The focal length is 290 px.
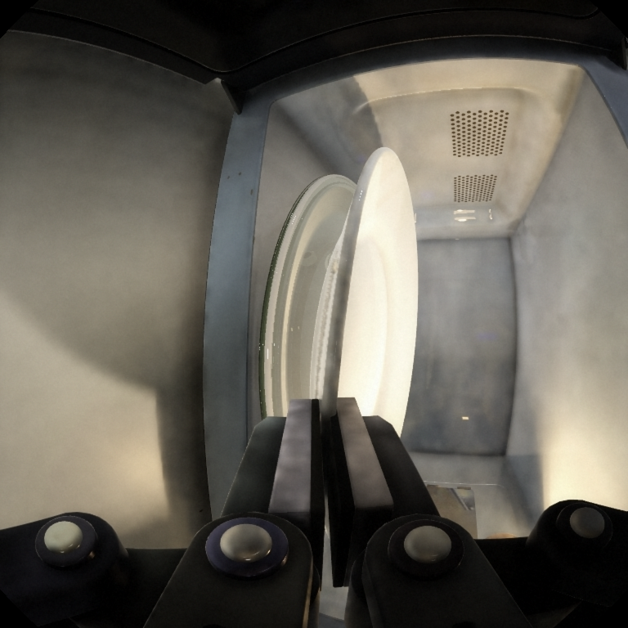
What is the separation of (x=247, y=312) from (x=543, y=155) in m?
0.225

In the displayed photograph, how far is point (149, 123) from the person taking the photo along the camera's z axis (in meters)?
0.106

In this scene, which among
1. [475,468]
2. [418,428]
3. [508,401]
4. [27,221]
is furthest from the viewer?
[418,428]

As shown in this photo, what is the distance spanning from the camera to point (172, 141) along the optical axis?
0.122m

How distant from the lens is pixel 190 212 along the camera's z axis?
139 mm

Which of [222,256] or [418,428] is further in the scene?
[418,428]

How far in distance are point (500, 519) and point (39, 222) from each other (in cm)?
33.0

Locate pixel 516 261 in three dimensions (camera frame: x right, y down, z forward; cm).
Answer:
(24.0, -6.3, 27.9)

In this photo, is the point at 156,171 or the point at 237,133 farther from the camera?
the point at 237,133

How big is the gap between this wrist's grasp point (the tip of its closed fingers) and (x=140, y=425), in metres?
0.096

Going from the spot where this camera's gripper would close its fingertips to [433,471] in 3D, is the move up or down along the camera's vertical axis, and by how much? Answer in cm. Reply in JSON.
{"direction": "down", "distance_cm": 14.5}

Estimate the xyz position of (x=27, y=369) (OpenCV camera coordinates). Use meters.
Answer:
(-0.102, 0.020, 0.065)

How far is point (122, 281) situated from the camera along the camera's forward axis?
4.13 inches

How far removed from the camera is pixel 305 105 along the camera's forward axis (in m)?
0.135

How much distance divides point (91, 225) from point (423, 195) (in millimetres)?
285

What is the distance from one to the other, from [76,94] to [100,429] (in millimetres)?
145

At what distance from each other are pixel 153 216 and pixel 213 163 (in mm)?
57

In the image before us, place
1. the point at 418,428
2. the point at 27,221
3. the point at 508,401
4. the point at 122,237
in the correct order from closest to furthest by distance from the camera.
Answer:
the point at 27,221, the point at 122,237, the point at 508,401, the point at 418,428

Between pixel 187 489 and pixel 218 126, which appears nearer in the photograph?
pixel 187 489

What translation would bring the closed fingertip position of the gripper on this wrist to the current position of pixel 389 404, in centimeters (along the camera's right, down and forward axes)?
(5.1, 3.4, 12.6)

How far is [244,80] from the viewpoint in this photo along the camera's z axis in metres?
0.122

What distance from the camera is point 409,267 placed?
0.196 metres

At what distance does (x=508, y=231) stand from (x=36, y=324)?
0.411 metres

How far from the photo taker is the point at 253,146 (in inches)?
5.13

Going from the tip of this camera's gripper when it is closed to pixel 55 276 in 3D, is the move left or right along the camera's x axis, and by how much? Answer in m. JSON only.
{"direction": "left", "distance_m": 0.099}

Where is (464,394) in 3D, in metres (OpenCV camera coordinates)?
(0.185, 0.099, 0.313)

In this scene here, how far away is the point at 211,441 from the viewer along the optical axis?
0.126 meters
